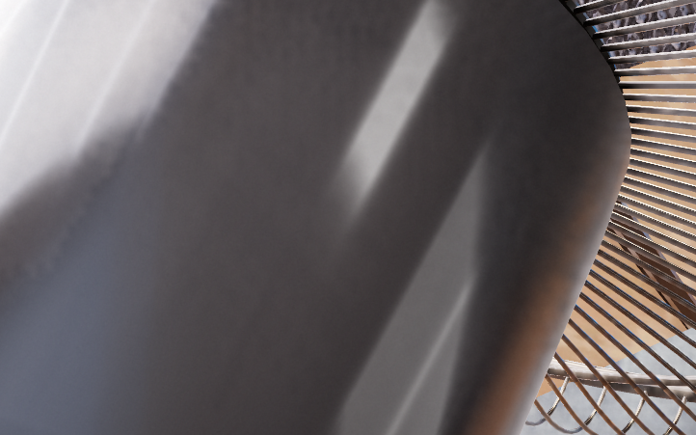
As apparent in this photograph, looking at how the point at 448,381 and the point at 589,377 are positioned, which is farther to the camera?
the point at 589,377

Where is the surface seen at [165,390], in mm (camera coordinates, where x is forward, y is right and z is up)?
(241, -25, -24)

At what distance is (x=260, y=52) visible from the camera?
0.263 meters

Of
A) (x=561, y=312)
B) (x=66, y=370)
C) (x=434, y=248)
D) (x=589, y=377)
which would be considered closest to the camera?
(x=66, y=370)

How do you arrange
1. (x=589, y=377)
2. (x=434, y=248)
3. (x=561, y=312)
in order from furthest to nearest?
(x=589, y=377) > (x=561, y=312) > (x=434, y=248)

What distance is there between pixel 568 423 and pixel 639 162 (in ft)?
2.512

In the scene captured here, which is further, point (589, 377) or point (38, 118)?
point (589, 377)

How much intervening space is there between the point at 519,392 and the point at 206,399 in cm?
6.4

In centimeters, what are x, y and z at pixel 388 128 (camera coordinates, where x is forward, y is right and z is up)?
(26.4, 0.6, 1.3)

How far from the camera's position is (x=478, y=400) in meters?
0.272

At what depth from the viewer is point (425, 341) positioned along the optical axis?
0.262 m

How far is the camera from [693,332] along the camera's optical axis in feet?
3.808

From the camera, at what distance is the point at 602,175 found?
0.300 metres

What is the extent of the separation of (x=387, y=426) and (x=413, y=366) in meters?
0.010

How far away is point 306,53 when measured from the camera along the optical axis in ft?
0.865

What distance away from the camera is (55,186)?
0.256 meters

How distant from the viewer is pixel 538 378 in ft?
0.968

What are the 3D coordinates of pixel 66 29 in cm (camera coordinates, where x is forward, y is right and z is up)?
(27.3, -4.4, 2.9)

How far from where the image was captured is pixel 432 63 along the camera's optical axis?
270 mm

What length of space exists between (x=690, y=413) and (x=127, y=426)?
0.227 meters

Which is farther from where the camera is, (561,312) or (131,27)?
(561,312)

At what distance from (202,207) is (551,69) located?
0.067 meters

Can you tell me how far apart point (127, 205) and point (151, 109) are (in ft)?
0.054
